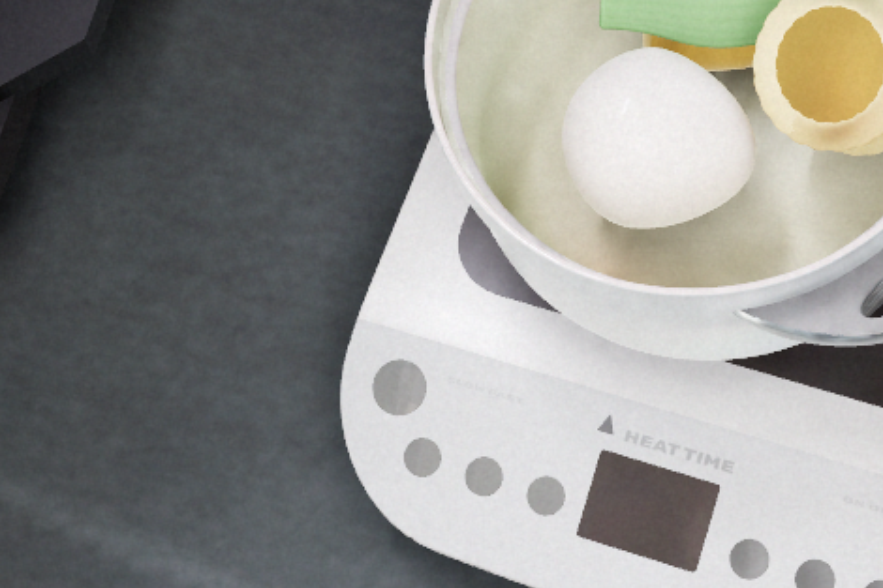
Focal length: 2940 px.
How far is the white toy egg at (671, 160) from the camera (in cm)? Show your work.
Real size: about 4.0 cm
Endpoints: (588, 77), (717, 206)
Size in pixels = sqrt((717 - 588)^2 + (206 - 77)^2) = 182 px
Depth = focal length * real size / size in pixels = 2940 * 4.0 / 182 = 64.6 cm
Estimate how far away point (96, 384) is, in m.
0.71
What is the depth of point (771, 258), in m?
0.66
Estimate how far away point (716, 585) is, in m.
0.64
